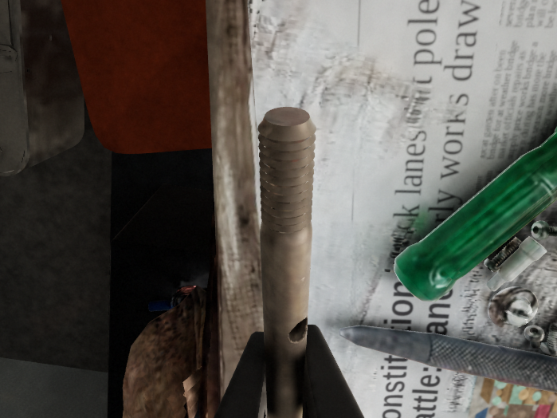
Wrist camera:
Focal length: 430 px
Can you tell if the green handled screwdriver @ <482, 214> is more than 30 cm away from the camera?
nope
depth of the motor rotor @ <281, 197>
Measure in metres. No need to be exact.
0.06 m
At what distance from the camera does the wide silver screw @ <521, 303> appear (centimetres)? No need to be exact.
16 cm
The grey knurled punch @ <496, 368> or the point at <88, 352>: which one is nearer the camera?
the grey knurled punch @ <496, 368>
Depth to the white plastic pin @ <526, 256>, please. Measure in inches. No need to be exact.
6 in
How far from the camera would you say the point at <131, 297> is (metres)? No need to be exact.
0.69 m
